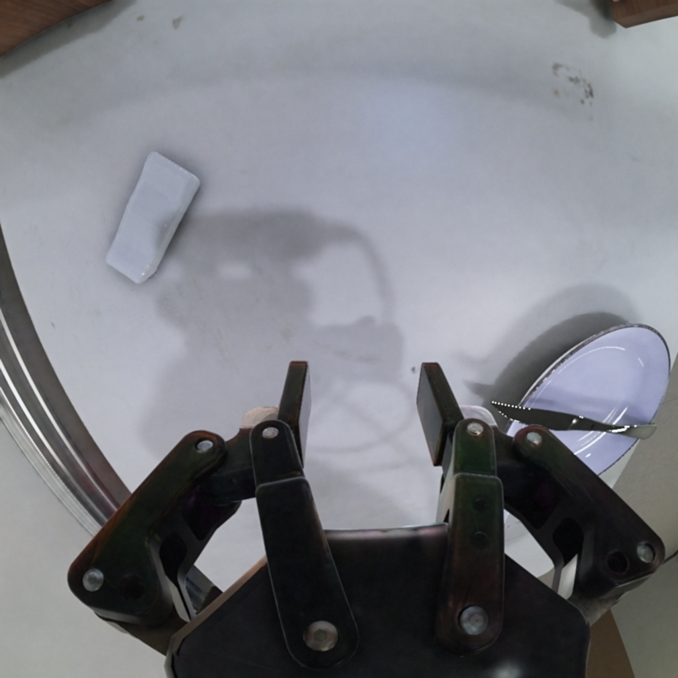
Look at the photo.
What distance separates the table knife at column 534, row 415 from the camera? Report lengths in millimetres. Reply in plain English. Answer: 203 millimeters or so.
ok so the point at column 567, row 641 and the point at column 619, row 216, which one is further away from the camera in this shot
Reply in plain English. Answer: the point at column 619, row 216
Can you see whether the point at column 102, row 377 or the point at column 347, row 170 is farther from the camera? Reply in plain English. Answer: My answer is the point at column 102, row 377.
distance camera the point at column 520, row 347
Report lengths in millimetres. Reply in plain English. Answer: That's 220 millimeters.
What's the depth to the point at column 672, row 230? Report lengths in millimetres. Reply in plain English. Answer: It's about 171 millimeters away.
Does the point at column 624, row 442 fall at a range of less than 400 millimeters from the camera? Reply YES or NO. Answer: YES
